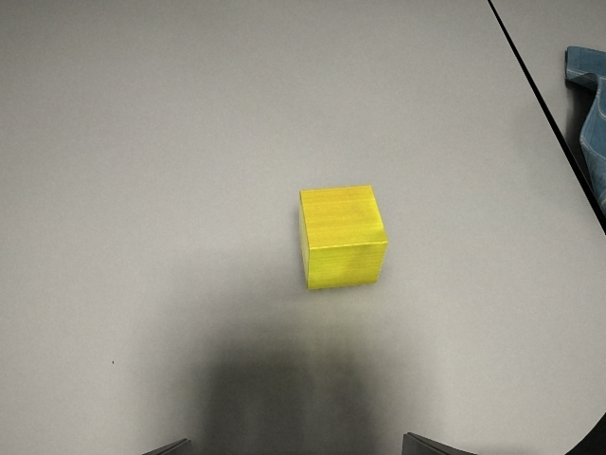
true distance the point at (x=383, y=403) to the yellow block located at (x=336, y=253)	9 centimetres
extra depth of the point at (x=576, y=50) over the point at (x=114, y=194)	14 centimetres
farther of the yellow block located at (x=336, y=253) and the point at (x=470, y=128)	The point at (x=470, y=128)
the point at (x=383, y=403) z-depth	25 centimetres
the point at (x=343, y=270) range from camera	28 centimetres
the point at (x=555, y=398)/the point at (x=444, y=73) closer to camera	The point at (x=555, y=398)
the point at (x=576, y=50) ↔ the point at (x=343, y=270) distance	43 centimetres
